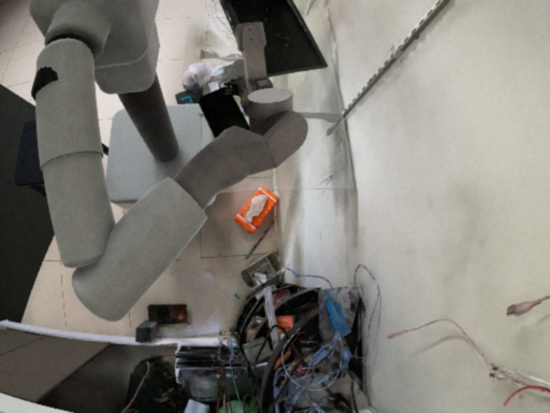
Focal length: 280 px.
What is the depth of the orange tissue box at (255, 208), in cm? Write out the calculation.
True size ~ 11.8 cm
Edge pixels: (247, 202), (266, 217)
Apparent size = sqrt((266 - 247)**2 + (217 - 202)**2) = 24 px
Distance from the camera = focal length * true size / apparent size = 280 * 11.8 / 24 = 137.7 cm
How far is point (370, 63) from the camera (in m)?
0.563
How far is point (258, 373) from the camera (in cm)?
75.8
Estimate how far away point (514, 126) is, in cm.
25.2
